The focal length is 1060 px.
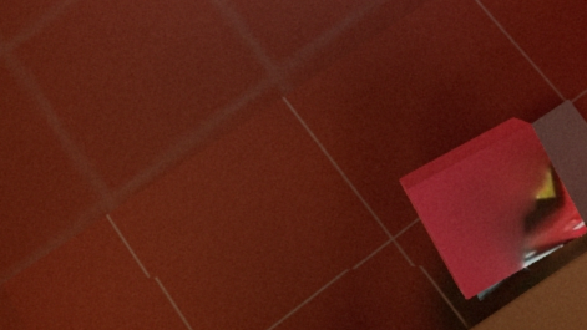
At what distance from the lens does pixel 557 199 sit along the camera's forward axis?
131.2 centimetres

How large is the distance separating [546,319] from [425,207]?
65.2 cm

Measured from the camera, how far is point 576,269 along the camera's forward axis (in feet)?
2.187

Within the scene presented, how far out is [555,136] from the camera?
4.662 ft

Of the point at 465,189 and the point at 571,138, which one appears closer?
the point at 465,189

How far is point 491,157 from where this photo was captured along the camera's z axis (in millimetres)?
1303

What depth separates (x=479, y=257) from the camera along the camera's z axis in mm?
1323

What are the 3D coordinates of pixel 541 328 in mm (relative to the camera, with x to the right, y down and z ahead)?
(155, 102, 662)

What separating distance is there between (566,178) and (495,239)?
15.9cm

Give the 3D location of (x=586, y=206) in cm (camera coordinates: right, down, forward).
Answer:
(38.6, 5.4, 139.1)

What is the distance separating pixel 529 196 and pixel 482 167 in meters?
0.069

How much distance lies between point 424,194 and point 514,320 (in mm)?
647

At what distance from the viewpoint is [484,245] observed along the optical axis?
132.1cm

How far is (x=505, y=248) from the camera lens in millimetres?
1322

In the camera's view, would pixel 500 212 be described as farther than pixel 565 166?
No

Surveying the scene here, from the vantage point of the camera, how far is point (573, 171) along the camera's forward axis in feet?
4.610

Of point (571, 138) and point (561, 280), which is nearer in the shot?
point (561, 280)
